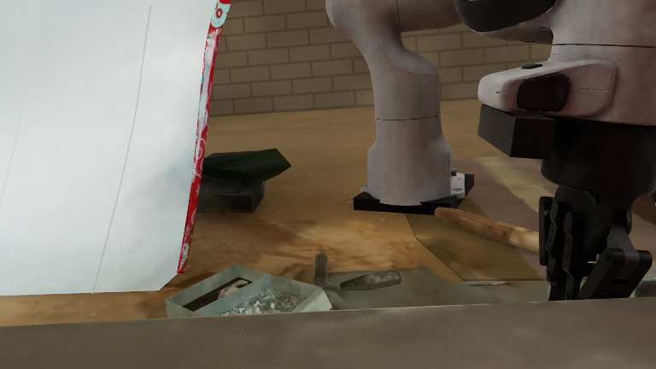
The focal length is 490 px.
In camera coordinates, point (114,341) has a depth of 11.1 in.
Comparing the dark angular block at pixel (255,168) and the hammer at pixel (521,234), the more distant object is the dark angular block.
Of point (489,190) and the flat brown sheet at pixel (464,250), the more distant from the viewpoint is point (489,190).
